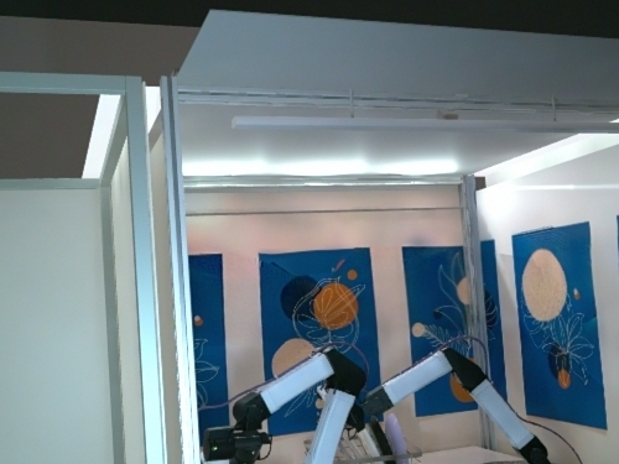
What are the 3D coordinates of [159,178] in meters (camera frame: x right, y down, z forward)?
(-0.333, -0.118, 1.760)

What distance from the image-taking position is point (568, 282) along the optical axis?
2.377 meters

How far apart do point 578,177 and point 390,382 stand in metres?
0.879

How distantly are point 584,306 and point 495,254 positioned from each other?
1.688 feet

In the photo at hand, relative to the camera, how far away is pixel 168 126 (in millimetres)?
1512

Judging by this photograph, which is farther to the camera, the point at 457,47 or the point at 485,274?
the point at 485,274

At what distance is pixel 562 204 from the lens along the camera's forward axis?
7.865ft

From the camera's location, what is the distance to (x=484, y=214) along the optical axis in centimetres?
283.7

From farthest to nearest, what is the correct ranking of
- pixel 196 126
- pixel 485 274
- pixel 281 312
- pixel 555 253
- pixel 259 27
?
pixel 485 274 > pixel 281 312 > pixel 555 253 > pixel 196 126 > pixel 259 27

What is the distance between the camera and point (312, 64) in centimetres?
150.6

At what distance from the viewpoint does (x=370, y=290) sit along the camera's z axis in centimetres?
276.1

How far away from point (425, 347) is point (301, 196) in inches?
27.82

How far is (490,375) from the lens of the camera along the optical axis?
282.5 centimetres

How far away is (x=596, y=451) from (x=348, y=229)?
109.3cm

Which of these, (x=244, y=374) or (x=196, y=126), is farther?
(x=244, y=374)

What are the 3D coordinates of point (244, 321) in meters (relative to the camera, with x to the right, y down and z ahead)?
(-0.216, 0.297, 2.608)

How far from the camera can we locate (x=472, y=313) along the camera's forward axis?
9.346 feet
